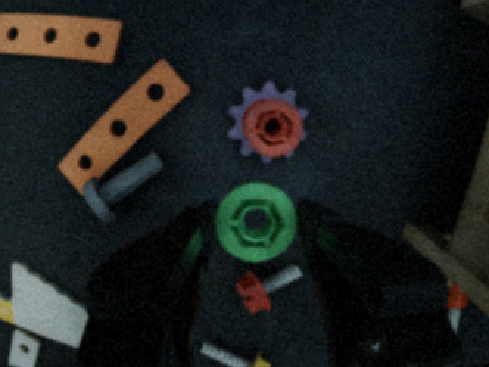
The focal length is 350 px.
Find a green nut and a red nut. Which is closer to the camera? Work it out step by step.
Green nut: pixel (285, 223), depth ≈ 14.6 cm
Red nut: pixel (293, 133), depth ≈ 20.2 cm
Comparison: 14.6 < 20.2
Answer: green nut
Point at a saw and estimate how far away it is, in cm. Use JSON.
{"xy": [50, 307], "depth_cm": 26.5}
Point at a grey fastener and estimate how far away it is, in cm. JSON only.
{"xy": [99, 192], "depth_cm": 22.0}
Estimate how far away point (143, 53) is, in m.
0.21
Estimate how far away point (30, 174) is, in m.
0.23
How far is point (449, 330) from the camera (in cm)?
7.3
